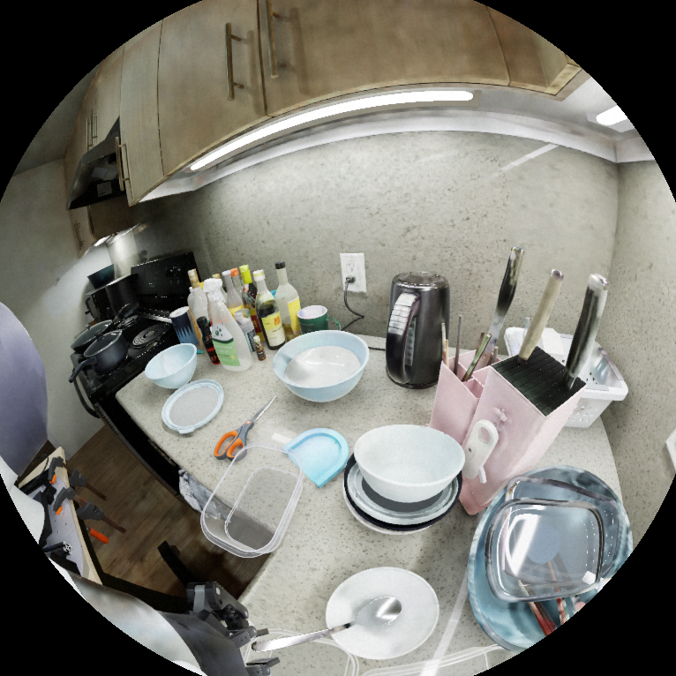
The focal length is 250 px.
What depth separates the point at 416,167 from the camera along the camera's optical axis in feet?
1.571

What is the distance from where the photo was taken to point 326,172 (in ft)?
1.875

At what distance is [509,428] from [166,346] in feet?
3.488

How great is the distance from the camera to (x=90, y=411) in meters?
0.566

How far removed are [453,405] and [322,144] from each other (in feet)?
2.226

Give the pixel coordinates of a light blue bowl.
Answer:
[404, 477]

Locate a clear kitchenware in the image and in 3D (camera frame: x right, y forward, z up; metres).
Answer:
(514, 538), at (0.196, 0.164, -0.223)

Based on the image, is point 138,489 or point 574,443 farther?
point 138,489

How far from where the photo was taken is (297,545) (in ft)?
0.935

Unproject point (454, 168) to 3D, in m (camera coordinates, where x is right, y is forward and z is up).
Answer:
(0.267, 0.442, 0.391)

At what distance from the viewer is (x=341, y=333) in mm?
633

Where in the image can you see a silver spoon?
(369,614)

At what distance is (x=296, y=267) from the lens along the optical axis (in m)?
0.773

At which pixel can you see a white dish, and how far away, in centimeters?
(416, 597), 17.9 centimeters

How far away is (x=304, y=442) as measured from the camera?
46.2 cm

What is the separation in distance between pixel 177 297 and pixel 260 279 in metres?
0.604

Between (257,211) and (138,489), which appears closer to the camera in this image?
(257,211)

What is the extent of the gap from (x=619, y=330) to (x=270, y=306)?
93.5 cm

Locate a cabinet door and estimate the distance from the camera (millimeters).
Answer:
[201,116], 317 millimeters

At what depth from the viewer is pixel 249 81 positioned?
0.254 metres

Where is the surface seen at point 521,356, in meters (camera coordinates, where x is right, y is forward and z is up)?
(0.218, 0.243, -0.023)

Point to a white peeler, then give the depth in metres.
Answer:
[477, 453], 0.267 metres

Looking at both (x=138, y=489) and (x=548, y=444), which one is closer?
(x=548, y=444)
